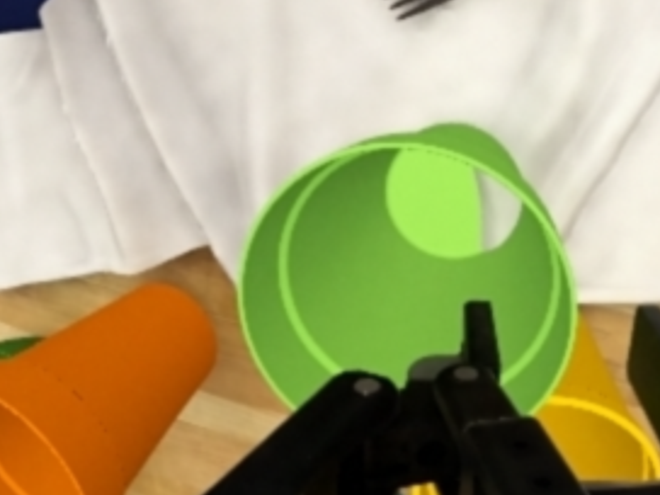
Which is at a greater distance from the camera, the orange cup at (23, 481) or pixel (217, 333)? Answer: The more distant is pixel (217, 333).
Depth to pixel (593, 37), please. In centimetres, please. Answer: Maybe 24.3 centimetres.
distance from pixel (209, 292) to the orange cup at (23, 481) (centimetres)? Answer: They're about 14.5 centimetres apart.
